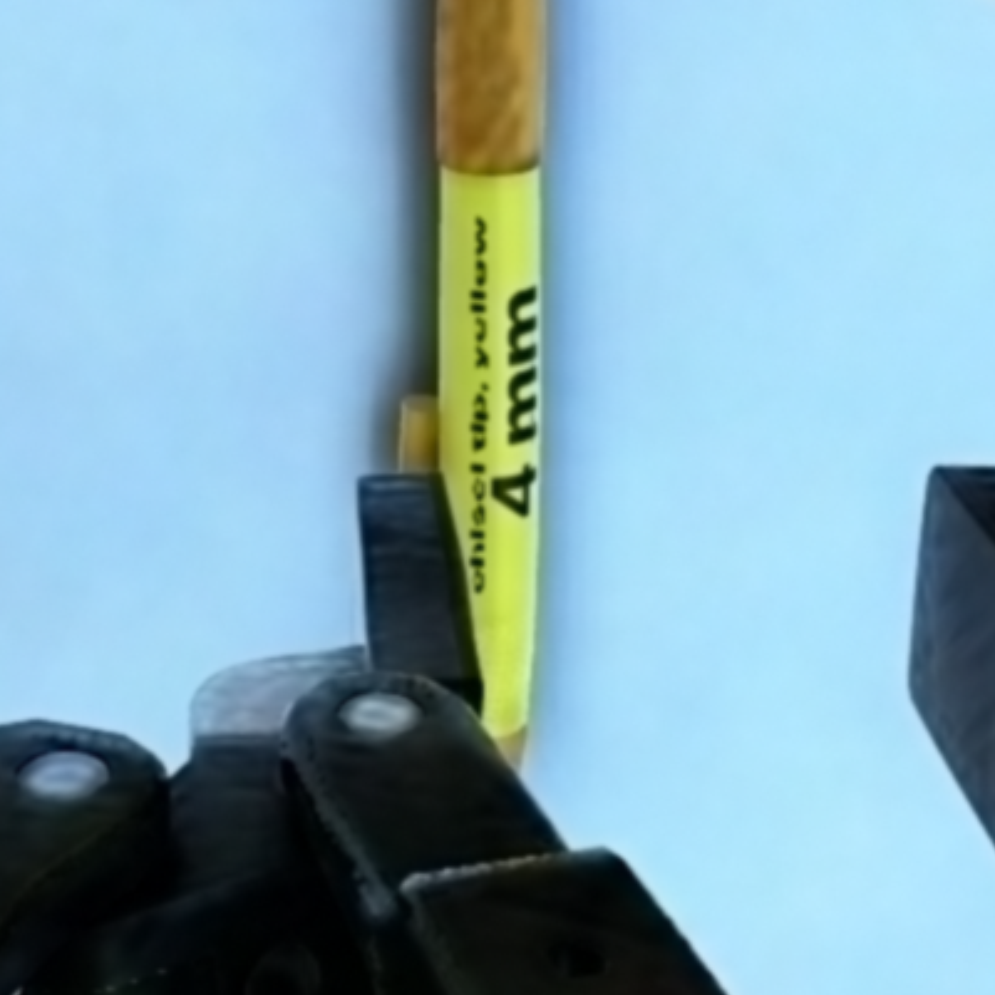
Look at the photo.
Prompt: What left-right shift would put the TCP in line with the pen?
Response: Left by 9mm

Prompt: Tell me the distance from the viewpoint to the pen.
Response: 231mm

